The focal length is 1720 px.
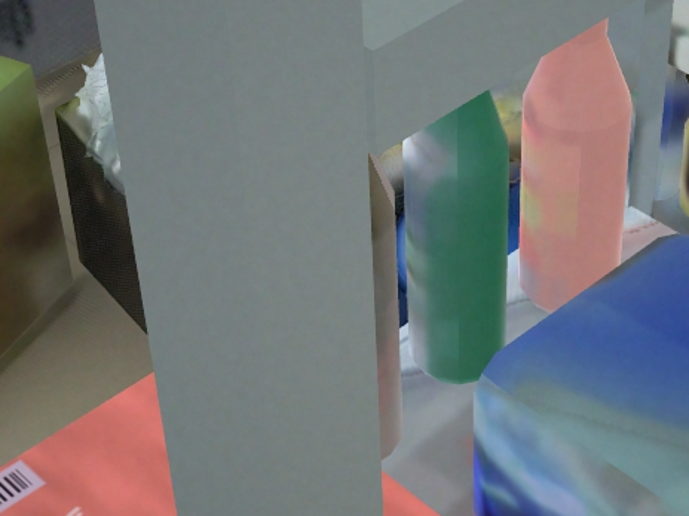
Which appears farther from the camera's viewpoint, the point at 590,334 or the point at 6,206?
the point at 6,206

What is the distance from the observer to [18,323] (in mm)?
2271

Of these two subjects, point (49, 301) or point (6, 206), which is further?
point (49, 301)

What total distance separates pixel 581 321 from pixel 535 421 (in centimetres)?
5.9

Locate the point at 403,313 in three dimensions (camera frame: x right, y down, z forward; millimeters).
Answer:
(71, 67, 2066)

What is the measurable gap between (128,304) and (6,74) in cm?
35.3

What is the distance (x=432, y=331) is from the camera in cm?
102.1

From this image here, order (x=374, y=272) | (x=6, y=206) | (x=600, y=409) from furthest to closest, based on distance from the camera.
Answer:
(x=6, y=206) → (x=374, y=272) → (x=600, y=409)

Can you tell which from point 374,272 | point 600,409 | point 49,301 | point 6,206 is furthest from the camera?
point 49,301

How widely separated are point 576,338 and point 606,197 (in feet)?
0.897

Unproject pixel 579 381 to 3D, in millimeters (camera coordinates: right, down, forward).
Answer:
(103, 54, 750)

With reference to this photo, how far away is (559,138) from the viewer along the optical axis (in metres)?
0.997

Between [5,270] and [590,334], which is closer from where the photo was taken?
[590,334]

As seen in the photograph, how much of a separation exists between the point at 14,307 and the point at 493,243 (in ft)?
4.503

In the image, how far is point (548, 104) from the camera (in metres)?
0.993

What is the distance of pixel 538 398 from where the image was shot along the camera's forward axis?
2.456ft

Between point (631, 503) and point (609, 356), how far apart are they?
74mm

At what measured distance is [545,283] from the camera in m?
1.074

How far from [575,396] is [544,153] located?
0.295 metres

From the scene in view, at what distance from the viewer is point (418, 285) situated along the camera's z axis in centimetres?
100.6

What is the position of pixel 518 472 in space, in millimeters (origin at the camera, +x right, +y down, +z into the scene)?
(78, 96, 769)

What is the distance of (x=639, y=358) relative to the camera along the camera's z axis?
29.89 inches

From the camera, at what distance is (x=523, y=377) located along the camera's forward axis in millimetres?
756
